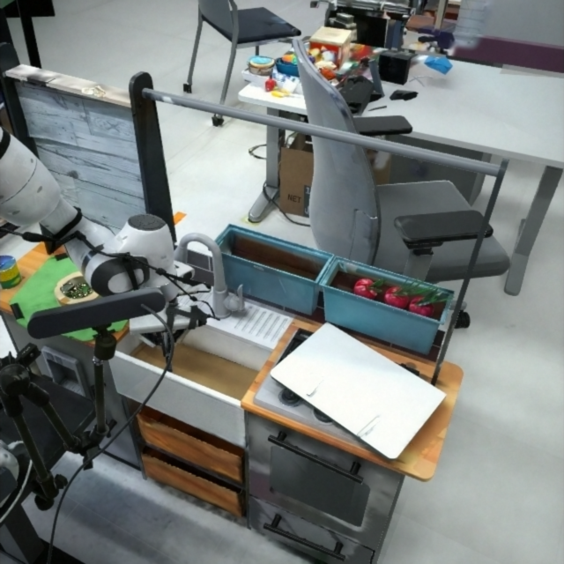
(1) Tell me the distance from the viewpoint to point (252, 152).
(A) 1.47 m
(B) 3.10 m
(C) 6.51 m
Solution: (B)
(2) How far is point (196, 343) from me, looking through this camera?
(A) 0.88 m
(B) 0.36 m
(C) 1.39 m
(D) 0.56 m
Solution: (C)
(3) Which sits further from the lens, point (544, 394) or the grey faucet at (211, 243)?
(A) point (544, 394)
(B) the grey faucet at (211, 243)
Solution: (A)
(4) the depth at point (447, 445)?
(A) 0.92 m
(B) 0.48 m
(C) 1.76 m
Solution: (C)
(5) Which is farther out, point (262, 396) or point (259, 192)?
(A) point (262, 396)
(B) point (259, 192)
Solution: (B)
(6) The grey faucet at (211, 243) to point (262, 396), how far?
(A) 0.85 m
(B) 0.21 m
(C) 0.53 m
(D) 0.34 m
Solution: (D)
